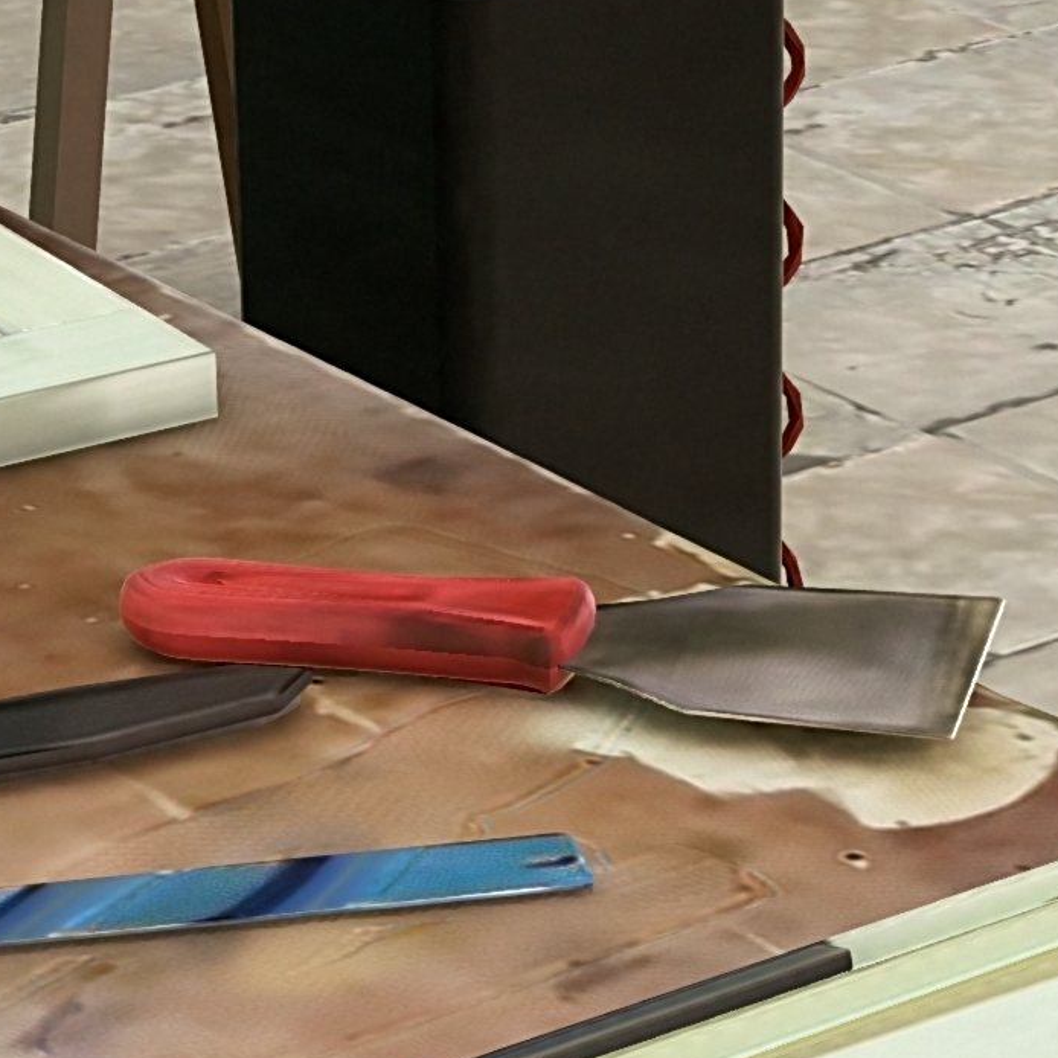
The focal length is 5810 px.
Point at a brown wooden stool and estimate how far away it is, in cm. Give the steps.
Position in the image: (76, 104)
Endpoints: (36, 87), (106, 92)
Span in the image = √((106 - 36)² + (92 - 87)²) = 70 px
Physical span ≈ 4.1 cm
Distance from the camera = focal length × physical span / span in the image = 5810 × 4.1 / 70 = 340.3 cm
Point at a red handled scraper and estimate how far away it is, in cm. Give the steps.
Position in the image: (709, 639)
Endpoints: (125, 625), (979, 668)
Span in the image = √((979 - 125)² + (668 - 625)²) = 855 px
Physical span ≈ 20.3 cm
Distance from the camera = focal length × physical span / span in the image = 5810 × 20.3 / 855 = 137.9 cm
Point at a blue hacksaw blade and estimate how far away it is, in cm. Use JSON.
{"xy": [83, 900], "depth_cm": 125.9}
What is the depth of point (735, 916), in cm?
125.7
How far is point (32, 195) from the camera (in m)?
3.445
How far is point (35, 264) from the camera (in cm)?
158.2
